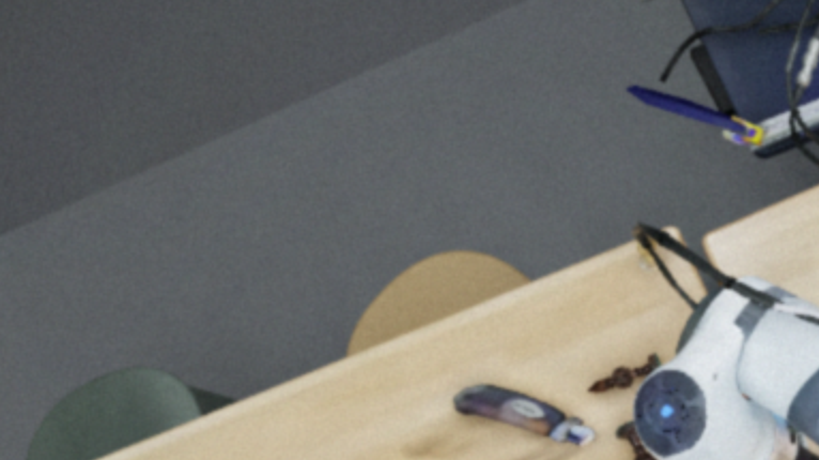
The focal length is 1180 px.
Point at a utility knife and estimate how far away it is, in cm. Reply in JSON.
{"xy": [554, 428], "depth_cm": 138.1}
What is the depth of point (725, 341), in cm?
96.2
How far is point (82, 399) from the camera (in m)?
2.012
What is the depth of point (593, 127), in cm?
267.4
